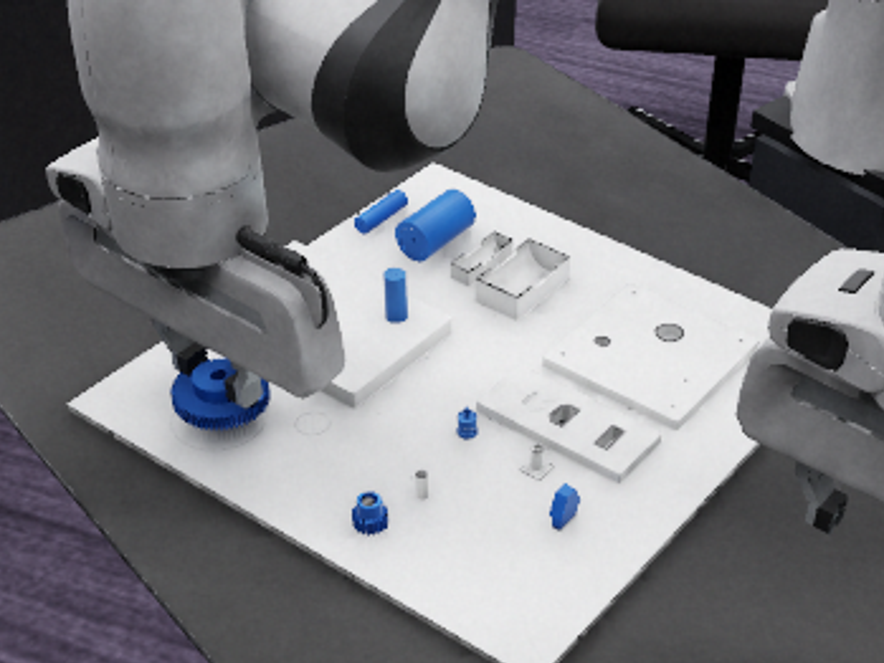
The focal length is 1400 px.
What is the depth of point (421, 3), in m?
0.711
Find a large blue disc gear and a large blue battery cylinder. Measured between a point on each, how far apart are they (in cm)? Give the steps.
Large blue disc gear: pixel (216, 408), depth: about 89.3 cm
Large blue battery cylinder: pixel (431, 221), depth: about 104.3 cm
Gap in the image plane: about 19.4 cm
Depth gap = 104.3 - 89.3 = 15.0 cm
Total distance = sqrt(gap in the image plane^2 + depth gap^2) = sqrt(19.4^2 + 15.0^2) = 24.5 cm
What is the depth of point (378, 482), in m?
0.889
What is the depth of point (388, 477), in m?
0.893
